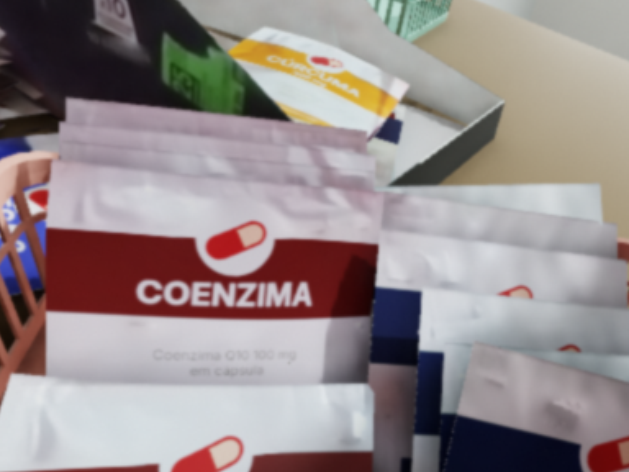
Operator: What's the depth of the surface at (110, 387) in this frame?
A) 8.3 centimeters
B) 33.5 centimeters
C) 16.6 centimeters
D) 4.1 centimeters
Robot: C
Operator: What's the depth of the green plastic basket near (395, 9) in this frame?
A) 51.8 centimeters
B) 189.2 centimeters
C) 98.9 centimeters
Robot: A
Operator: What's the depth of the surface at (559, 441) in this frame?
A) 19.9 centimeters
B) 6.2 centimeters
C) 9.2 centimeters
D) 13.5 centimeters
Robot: D
